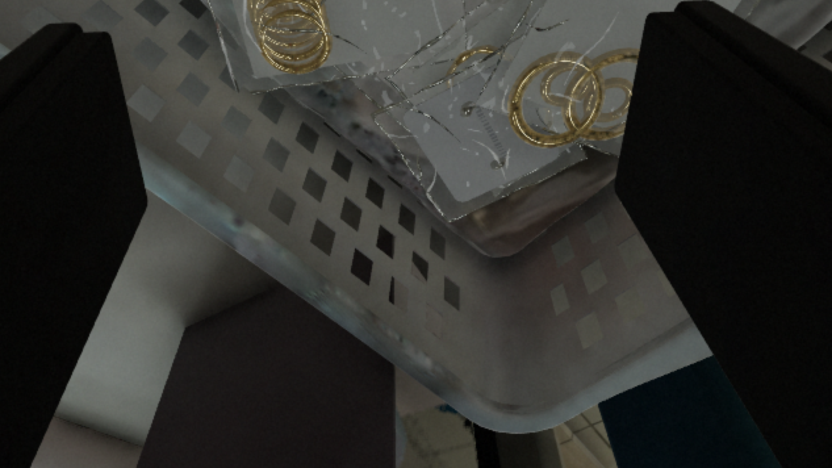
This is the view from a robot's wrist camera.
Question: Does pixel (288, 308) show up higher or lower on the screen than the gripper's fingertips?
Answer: Lower.

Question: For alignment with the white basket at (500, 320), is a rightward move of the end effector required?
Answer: Yes.

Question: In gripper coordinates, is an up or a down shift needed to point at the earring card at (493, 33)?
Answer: Down.

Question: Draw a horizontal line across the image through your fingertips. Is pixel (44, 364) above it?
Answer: No.

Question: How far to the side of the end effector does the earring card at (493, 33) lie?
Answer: 0.035 m right.

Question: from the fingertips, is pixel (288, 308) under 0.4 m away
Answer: Yes.

